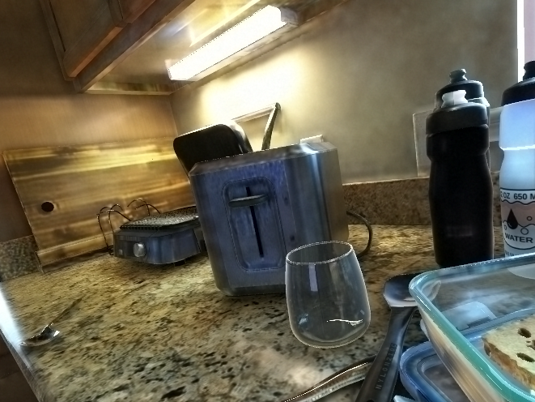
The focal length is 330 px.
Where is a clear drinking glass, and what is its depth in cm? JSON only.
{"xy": [317, 306], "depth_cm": 29.3}
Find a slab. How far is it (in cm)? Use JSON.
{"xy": [70, 259], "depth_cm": 89.1}
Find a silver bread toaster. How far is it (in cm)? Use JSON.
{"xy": [286, 203], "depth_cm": 40.1}
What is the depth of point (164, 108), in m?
1.172
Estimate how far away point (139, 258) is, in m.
0.712
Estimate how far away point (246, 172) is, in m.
0.402
